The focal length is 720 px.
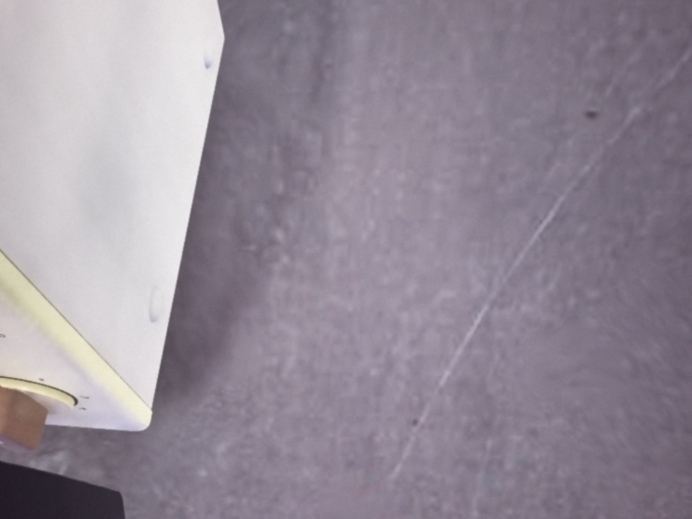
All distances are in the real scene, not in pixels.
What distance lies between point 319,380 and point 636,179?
0.624ft

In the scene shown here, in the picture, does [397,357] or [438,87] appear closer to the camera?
[397,357]

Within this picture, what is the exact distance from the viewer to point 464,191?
14.17 inches

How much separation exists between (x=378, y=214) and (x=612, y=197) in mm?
117

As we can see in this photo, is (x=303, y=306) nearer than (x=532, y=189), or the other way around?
(x=303, y=306)

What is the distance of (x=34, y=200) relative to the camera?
0.17 m

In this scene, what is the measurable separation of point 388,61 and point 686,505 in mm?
262

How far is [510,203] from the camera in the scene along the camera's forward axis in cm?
35.7

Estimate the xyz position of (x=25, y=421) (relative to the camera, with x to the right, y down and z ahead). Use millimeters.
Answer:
(-103, 52, 231)

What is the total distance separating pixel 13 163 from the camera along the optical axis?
0.16m

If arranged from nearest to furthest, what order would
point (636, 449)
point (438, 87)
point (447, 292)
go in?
point (636, 449), point (447, 292), point (438, 87)

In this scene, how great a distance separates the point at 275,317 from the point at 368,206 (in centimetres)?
7.3

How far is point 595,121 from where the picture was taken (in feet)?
1.24

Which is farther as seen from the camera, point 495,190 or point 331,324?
point 495,190

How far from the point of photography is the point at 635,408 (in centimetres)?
31.2

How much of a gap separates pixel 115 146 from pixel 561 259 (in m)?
0.22

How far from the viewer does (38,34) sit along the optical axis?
165 mm

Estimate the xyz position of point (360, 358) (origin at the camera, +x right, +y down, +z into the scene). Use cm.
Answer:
(0.7, 4.5, 32.1)

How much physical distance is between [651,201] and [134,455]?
0.27m

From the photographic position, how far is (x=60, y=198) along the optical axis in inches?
7.17

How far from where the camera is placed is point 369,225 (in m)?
0.35

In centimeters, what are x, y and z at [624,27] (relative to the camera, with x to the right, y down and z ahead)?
(15.8, -13.2, 40.9)

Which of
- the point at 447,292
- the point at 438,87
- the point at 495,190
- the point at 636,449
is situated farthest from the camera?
the point at 438,87
